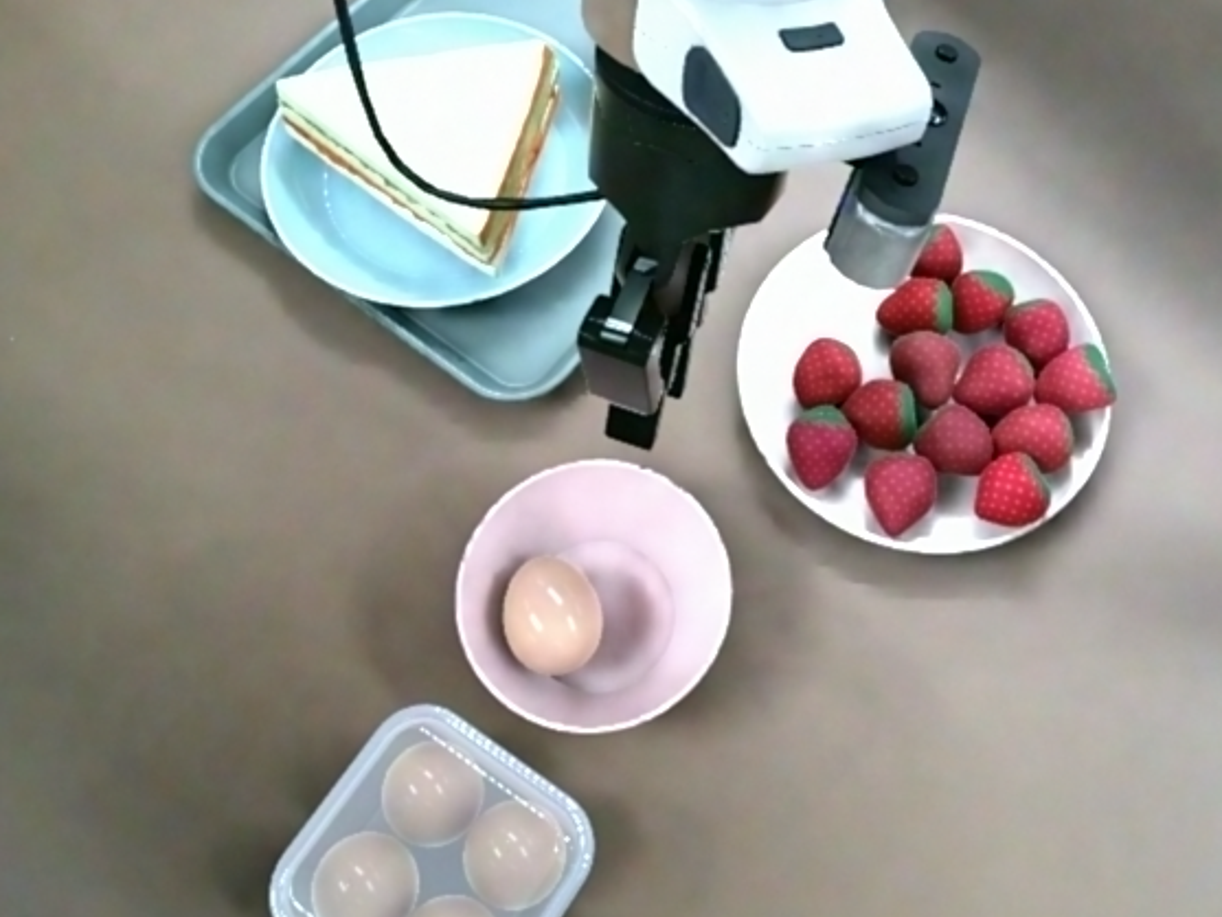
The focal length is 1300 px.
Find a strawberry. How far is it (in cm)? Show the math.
Position in the image: (832, 378)
Endpoints: (791, 372), (861, 372)
Apparent size = 861 - 791 = 70 px
Actual size ≈ 3.4 cm
Distance = focal length * actual size / apparent size = 1300 * 3.4 / 70 = 63.1 cm
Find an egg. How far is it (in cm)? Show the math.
Position in the image: (558, 635)
Endpoints: (552, 557), (552, 675)
Apparent size = 675 - 557 = 118 px
Actual size ≈ 5.0 cm
Distance = focal length * actual size / apparent size = 1300 * 5.0 / 118 = 55.1 cm
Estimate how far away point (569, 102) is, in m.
0.72
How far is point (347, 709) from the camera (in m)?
0.58
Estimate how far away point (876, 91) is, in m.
0.39
